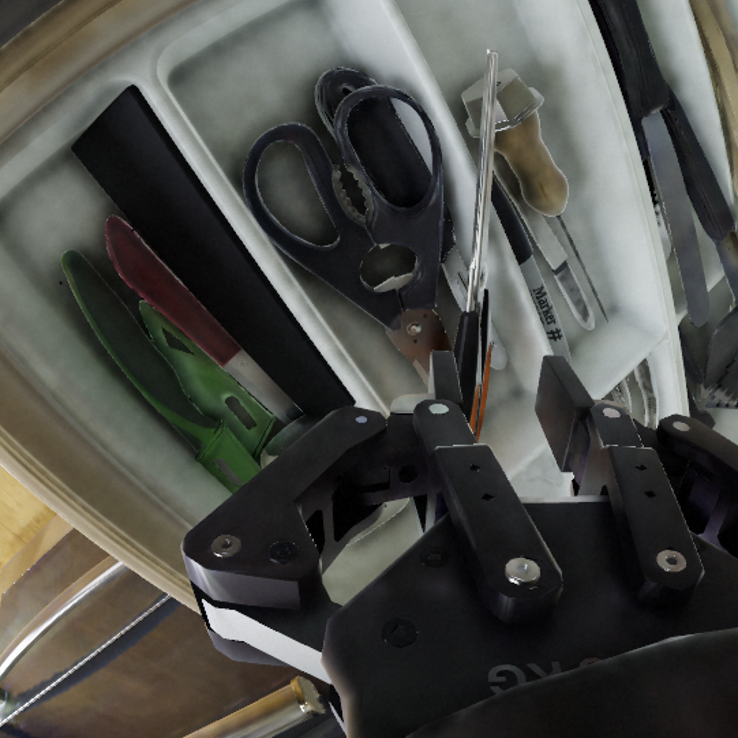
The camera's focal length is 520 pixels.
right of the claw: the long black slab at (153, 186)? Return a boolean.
false
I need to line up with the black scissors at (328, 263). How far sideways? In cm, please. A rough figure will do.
left: 6 cm
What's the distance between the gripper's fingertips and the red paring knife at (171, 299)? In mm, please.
142 mm
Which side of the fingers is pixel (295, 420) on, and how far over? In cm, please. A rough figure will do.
left: 9 cm
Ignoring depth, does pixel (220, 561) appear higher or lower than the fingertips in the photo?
lower
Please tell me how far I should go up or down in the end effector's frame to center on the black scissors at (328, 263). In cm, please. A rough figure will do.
up: 2 cm
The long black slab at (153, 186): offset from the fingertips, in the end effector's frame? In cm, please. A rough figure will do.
left: 12 cm, up: 7 cm and forward: 3 cm
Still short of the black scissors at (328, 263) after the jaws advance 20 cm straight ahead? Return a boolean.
false
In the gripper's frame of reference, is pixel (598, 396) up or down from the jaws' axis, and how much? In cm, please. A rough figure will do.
down: 7 cm
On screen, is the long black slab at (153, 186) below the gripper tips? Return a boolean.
false
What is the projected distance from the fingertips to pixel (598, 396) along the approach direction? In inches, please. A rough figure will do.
5 in
